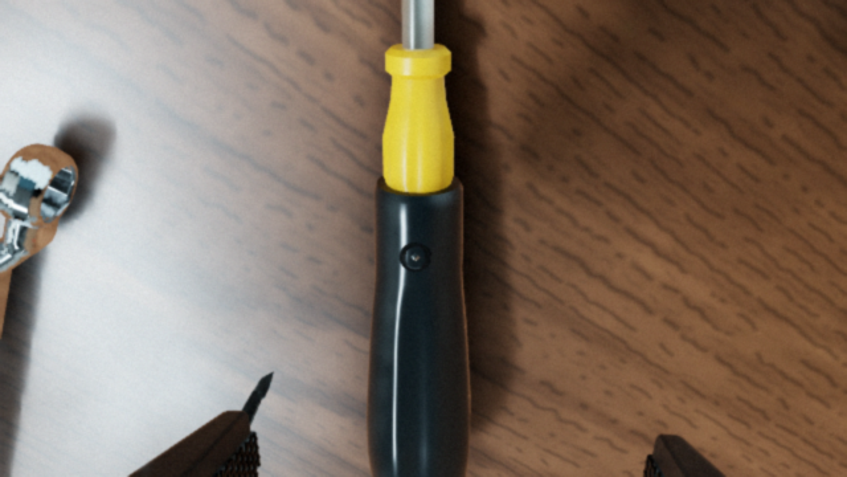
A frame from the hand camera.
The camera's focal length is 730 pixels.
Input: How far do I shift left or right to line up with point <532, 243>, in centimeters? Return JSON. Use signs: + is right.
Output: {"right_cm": 1.5}
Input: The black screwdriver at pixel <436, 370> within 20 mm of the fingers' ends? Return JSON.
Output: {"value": false}
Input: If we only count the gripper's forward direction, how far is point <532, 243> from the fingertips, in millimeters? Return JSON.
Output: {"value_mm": 61}
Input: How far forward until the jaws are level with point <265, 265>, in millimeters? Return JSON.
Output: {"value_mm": 60}
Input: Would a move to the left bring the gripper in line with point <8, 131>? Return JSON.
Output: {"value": true}
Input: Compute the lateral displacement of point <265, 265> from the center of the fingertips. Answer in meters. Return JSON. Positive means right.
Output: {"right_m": -0.043}
